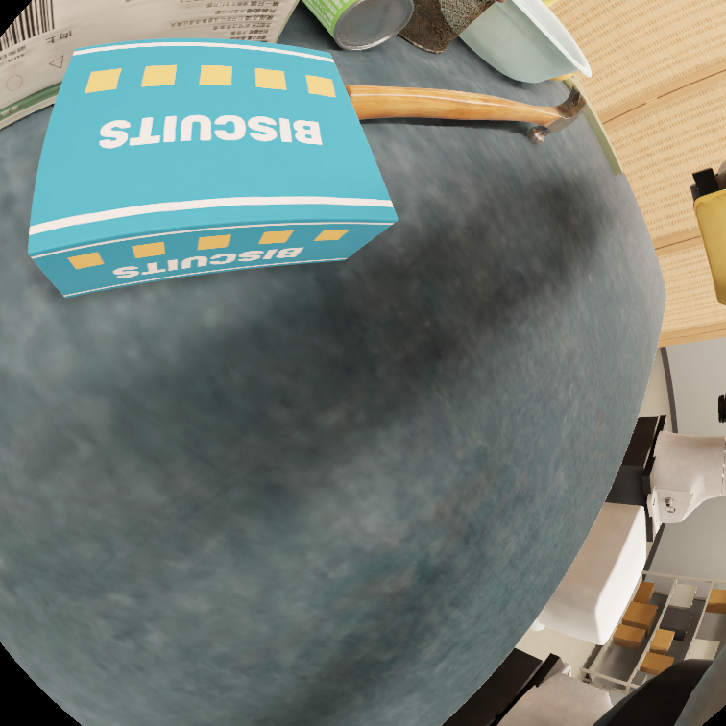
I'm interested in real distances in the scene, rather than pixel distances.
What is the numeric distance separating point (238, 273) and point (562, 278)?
30.5 centimetres

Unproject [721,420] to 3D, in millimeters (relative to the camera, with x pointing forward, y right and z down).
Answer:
(56, 100, 19)

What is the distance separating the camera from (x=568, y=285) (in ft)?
1.003

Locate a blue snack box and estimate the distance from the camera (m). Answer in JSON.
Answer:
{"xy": [123, 175], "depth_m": 0.081}

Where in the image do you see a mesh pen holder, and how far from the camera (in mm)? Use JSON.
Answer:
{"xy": [429, 46], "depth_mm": 243}

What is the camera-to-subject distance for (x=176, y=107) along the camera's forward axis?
0.290ft

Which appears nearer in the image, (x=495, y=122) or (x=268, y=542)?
(x=268, y=542)

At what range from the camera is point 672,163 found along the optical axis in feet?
2.102

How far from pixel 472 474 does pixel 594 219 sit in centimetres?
42.3

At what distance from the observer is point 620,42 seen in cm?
47.4

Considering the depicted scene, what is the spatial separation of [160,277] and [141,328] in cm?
2.4

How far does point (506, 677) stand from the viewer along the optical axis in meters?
0.261

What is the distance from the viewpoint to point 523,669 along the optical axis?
259 mm

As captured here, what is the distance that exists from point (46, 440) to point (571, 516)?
40.9 centimetres

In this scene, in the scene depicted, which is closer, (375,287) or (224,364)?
(224,364)

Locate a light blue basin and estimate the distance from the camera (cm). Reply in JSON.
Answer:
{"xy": [514, 48], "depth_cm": 24.8}

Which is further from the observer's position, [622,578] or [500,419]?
[622,578]

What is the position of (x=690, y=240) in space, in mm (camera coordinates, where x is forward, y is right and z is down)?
(718, 1114, -401)

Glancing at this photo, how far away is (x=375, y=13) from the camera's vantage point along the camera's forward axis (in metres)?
0.157

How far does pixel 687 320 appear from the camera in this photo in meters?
0.966
